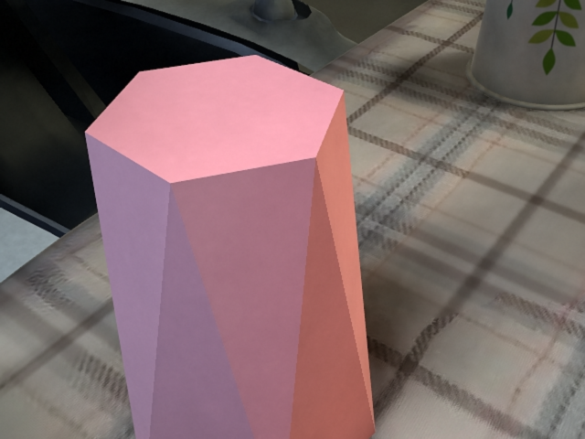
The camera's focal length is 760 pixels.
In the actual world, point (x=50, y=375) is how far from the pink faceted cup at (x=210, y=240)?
4.4 in
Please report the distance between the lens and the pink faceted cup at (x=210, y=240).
5.7 in
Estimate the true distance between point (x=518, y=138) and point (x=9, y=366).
8.9 in
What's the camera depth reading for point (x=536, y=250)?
10.6 in
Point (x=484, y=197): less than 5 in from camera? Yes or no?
no
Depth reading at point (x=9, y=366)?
9.1 in
